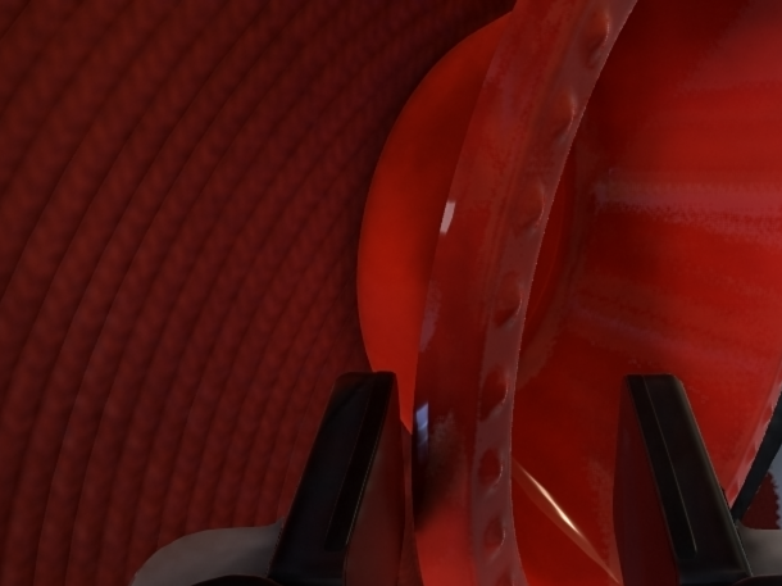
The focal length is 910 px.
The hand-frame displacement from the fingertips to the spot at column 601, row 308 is 0.022 meters to the right, 0.029 meters down and 0.102 meters forward.
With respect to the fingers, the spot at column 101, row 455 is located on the left.
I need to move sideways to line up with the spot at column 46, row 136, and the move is 0.052 meters to the left.
